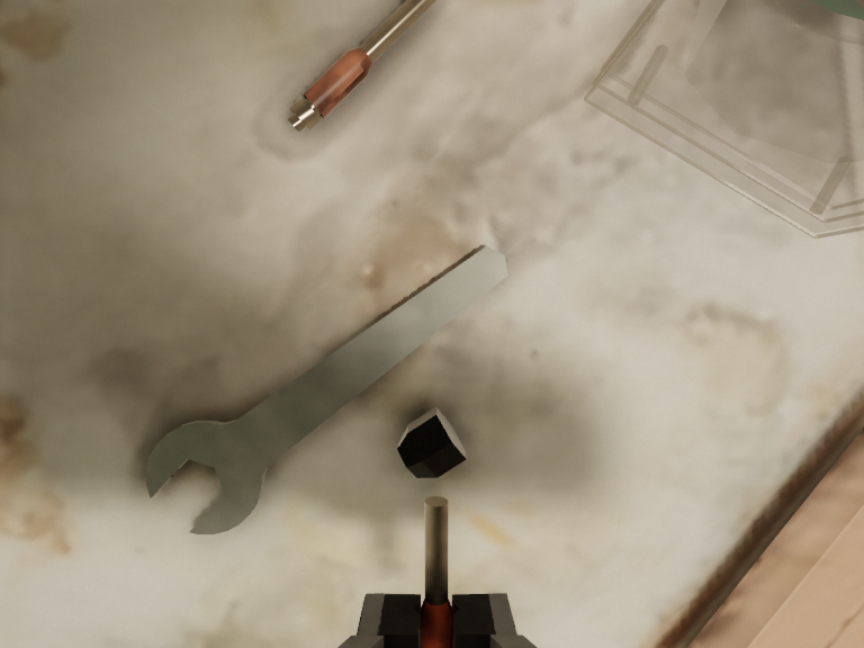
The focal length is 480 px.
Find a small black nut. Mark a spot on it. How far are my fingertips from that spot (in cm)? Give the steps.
Where the fingertips would meet: at (436, 613), depth ≈ 12.9 cm
Small black nut: at (429, 437), depth ≈ 14.8 cm
Forward = object depth - fingertip depth = 14.8 - 12.9 = 1.9 cm
Right of the fingertips ≈ -0.2 cm
Down from the fingertips ≈ -4.4 cm
Total distance = √(forward² + right² + down²) = √(1.9² + (-0.2)² + (-4.4)²) = 4.8 cm
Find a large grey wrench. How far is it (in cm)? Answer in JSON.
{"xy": [290, 423], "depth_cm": 16.2}
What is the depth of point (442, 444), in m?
0.15
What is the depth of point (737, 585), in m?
0.17
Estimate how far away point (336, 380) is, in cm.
16.1
